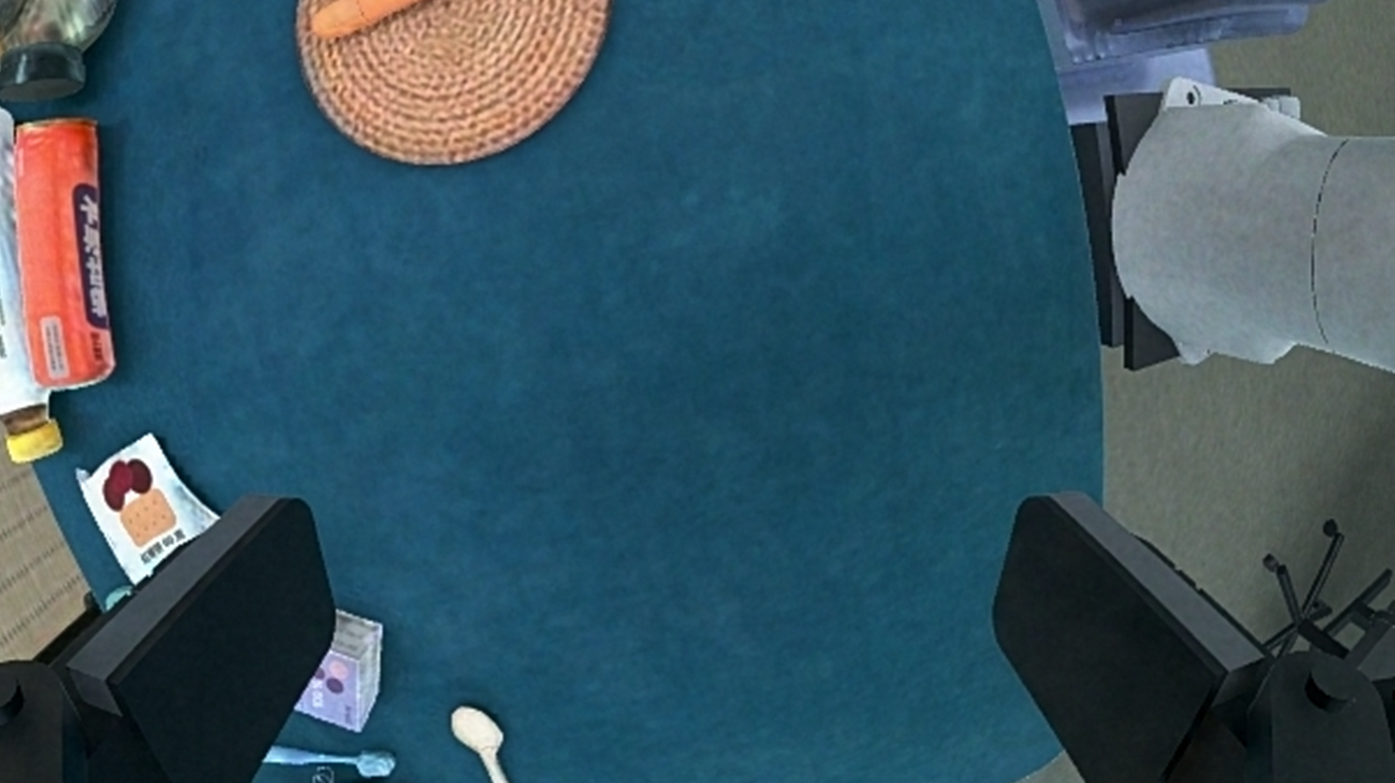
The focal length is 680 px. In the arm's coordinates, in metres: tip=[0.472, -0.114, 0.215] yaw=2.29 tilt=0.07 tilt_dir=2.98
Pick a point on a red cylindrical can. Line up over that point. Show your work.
Red cylindrical can: at (56, 147)
Where the gripper would land: (629, 280)
Gap right in the image ≈ -0.310 m
Gap up in the image ≈ 0.086 m
Image right, in the arm's axes = (cos(yaw), sin(yaw)) = (cos(2.29), sin(2.29)) = (-0.659, 0.752)
Image up, in the arm's axes = (-sin(yaw), cos(yaw)) = (-0.752, -0.659)
Move = gap right × image right + gap up × image up = -0.310 × (-0.659, 0.752) + 0.086 × (-0.752, -0.659) = (0.140, -0.290) m
New position = tip + move = (0.472, -0.114) + (0.140, -0.290) = (0.612, -0.404) m
Distance to move = √(0.140² + (-0.290)²) = 0.322 m
Lined up before moving (within 0.02 m)? 0.322 ≥ 0.02, so no
